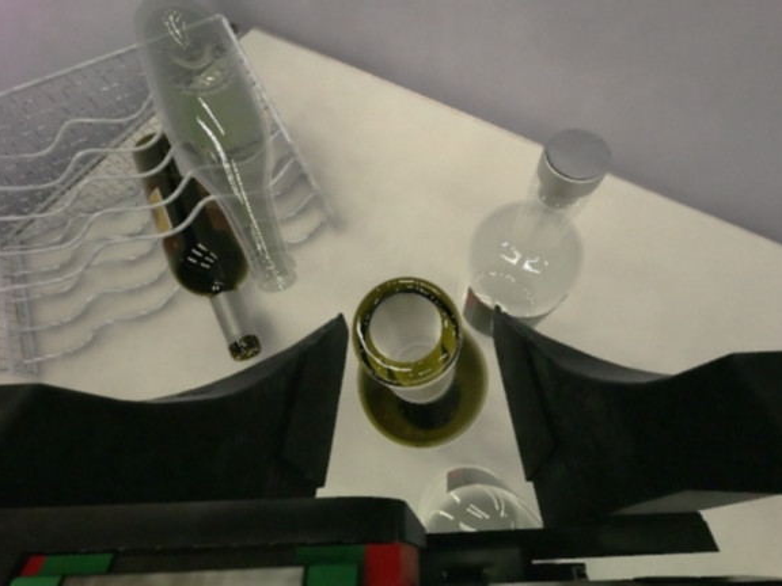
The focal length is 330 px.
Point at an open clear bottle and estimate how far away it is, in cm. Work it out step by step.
Position in the image: (188, 73)
Edges: (180, 160), (267, 121)
Span in the image = sqrt((267 - 180)^2 + (160 - 121)^2) = 95 px
Physical span: about 7.6 cm
Depth = focal length * physical span / span in the image = 330 * 7.6 / 95 = 26.4 cm
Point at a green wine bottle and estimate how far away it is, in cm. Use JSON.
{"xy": [418, 331], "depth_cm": 13.0}
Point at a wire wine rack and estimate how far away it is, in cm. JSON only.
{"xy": [25, 293], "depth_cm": 40.4}
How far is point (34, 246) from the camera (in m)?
0.418
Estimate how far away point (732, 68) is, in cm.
30.7
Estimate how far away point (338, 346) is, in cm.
13.9
